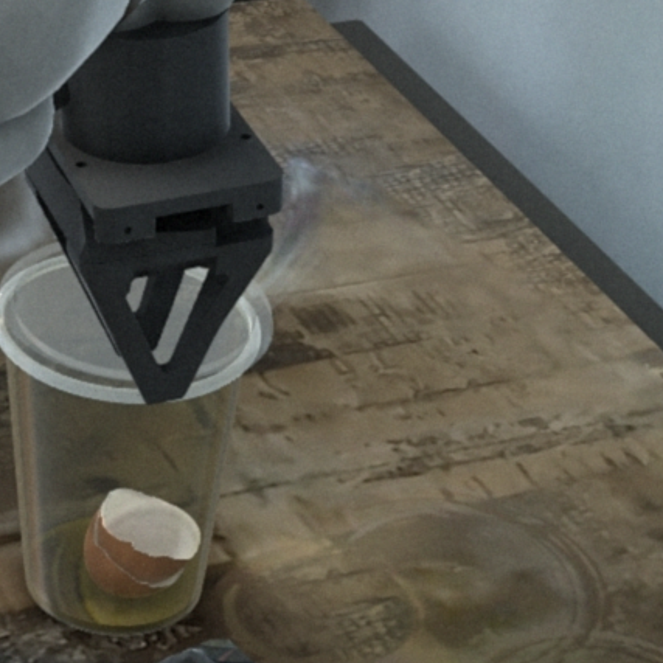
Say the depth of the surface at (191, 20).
0.91 metres
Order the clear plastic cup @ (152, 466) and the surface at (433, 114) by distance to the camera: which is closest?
The clear plastic cup @ (152, 466)
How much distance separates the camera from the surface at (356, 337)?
1.40 metres
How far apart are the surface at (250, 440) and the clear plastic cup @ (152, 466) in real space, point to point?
0.19 metres
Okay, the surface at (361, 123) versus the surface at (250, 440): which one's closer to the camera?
The surface at (250, 440)
